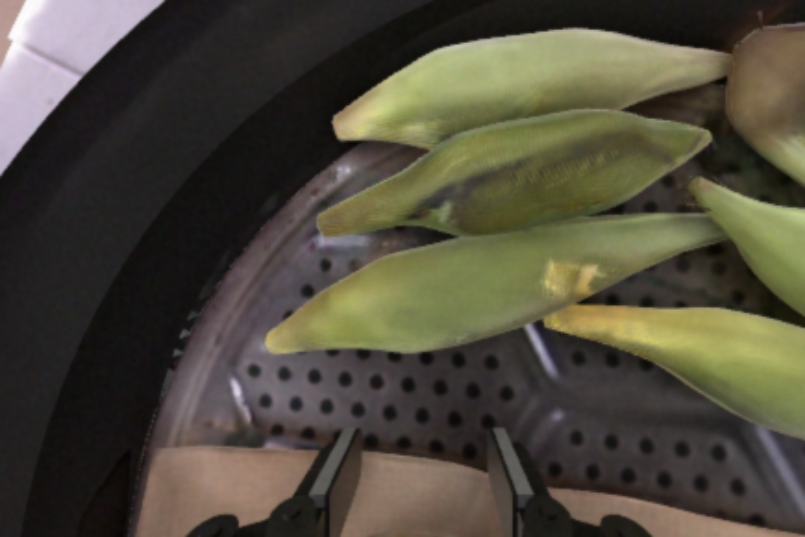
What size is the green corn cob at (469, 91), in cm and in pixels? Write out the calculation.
Actual span ~ 16.5 cm
Opposite edges: (333, 120), (687, 46)
Span in pixels = sqrt((687 - 333)**2 + (120 - 46)**2) = 362 px
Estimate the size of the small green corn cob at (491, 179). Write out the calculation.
Actual span ~ 17.9 cm
Opposite edges: (316, 218), (710, 132)
Span in pixels = sqrt((710 - 316)**2 + (218 - 132)**2) = 403 px
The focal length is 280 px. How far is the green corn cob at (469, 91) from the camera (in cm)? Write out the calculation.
Distance from the camera = focal length * actual span / span in pixels = 280 * 16.5 / 362 = 12.8 cm
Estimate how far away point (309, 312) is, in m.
0.116
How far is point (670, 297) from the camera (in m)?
0.143
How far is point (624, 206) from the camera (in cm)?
14.8
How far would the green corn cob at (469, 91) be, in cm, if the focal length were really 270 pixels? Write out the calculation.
Distance from the camera = focal length * actual span / span in pixels = 270 * 16.5 / 362 = 12.3 cm
